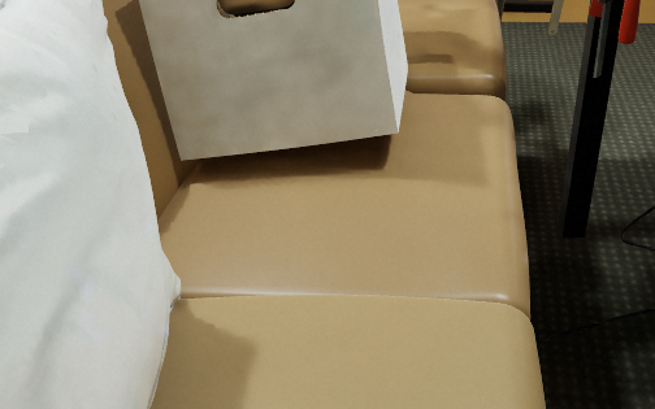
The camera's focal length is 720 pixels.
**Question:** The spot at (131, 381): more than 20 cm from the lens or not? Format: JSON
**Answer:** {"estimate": true}

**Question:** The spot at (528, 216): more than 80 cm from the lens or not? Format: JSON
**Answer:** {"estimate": true}

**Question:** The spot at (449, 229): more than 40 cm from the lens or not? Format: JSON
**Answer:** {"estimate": true}

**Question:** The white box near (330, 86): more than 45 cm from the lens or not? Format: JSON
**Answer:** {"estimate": true}

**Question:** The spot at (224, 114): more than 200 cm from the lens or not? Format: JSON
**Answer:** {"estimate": false}

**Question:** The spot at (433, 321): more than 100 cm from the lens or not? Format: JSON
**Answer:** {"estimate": false}

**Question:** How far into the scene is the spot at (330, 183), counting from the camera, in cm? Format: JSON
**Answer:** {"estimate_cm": 100.4}

